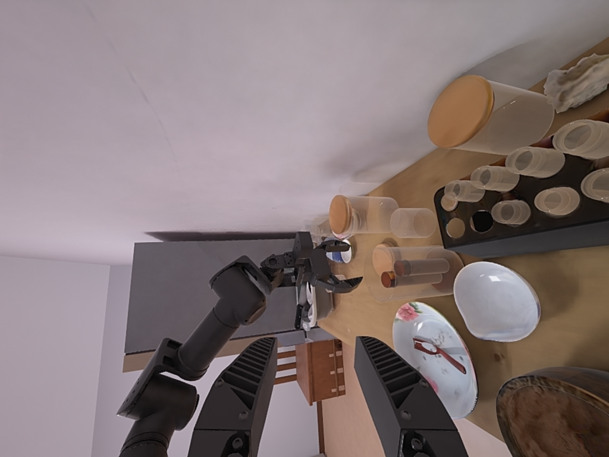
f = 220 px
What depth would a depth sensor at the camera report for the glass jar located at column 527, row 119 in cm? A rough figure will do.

28

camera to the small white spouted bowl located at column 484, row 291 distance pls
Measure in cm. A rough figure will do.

37

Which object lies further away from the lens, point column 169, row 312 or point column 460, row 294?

point column 169, row 312

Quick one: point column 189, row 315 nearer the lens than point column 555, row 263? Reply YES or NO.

NO.

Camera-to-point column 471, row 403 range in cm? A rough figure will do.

36

